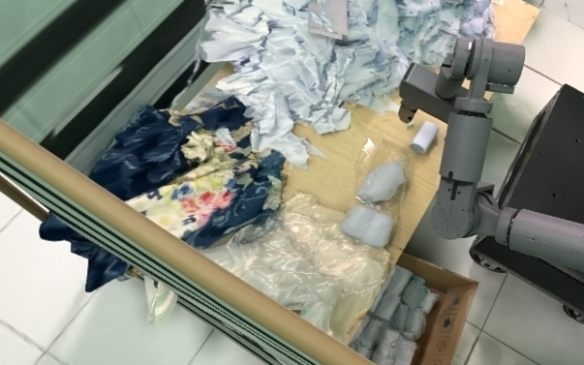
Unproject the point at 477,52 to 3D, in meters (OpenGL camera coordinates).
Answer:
(0.291, 0.203, -0.726)

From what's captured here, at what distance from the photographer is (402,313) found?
1355 mm

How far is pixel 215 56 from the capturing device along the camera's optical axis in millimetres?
1299

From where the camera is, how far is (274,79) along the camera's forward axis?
124.5cm

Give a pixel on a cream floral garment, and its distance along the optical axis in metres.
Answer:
(176, 208), 1.123 metres

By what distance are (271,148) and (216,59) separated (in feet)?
0.91

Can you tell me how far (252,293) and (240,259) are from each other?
2.465 ft

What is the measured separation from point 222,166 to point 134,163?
0.19m

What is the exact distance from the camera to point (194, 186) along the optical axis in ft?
3.69

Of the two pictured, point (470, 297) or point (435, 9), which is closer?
point (470, 297)

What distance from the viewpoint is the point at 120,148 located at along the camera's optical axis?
1189mm

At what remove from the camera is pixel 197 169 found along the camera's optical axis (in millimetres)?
1146

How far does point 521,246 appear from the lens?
2.471 ft

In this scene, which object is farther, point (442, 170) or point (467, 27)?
point (467, 27)

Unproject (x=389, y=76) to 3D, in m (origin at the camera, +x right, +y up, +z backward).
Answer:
(0.267, 0.289, -1.290)

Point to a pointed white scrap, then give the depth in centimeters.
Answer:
(294, 152), 123.6 centimeters

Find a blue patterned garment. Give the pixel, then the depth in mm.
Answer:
(253, 203), 1151 mm

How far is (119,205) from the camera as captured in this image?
32.9cm

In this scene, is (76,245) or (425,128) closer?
(76,245)

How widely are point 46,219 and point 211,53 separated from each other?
55.7 centimetres
